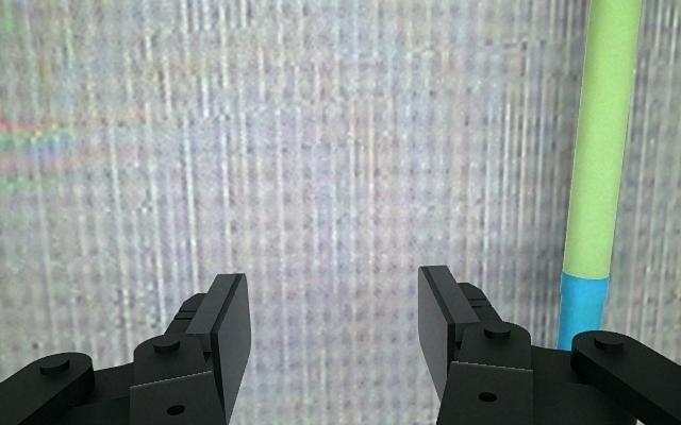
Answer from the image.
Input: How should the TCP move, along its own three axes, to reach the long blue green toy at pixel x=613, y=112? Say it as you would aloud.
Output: Four inches to the right; two inches up; three inches forward
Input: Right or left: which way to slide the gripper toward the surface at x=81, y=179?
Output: Left
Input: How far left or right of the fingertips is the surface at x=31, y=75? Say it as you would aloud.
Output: Five inches to the left
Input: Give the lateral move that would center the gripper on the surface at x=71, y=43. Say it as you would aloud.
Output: Four inches to the left
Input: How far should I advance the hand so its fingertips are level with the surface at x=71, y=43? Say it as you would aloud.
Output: Five inches
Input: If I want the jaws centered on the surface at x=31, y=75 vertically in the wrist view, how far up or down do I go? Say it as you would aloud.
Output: Two inches up
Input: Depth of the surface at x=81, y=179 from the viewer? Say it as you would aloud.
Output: Ten inches
